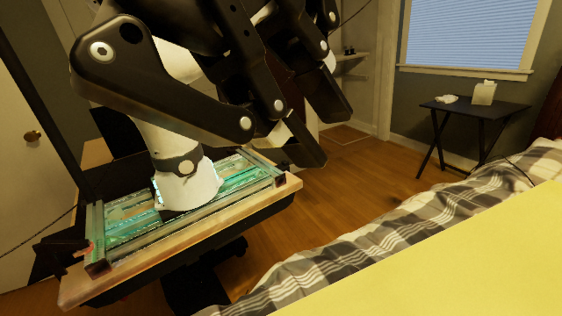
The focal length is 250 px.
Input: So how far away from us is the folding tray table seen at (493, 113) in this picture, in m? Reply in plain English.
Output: Roughly 1.56 m from the viewpoint.
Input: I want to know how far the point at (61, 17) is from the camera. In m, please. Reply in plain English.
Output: Around 1.37 m.
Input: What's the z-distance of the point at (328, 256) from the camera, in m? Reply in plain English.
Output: I'd estimate 0.70 m.
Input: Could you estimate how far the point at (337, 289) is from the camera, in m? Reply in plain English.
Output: That's 0.20 m.
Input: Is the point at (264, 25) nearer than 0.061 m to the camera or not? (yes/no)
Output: no
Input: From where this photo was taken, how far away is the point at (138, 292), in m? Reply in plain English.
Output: Its depth is about 1.46 m.
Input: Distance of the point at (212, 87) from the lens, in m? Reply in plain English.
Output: Roughly 1.85 m.
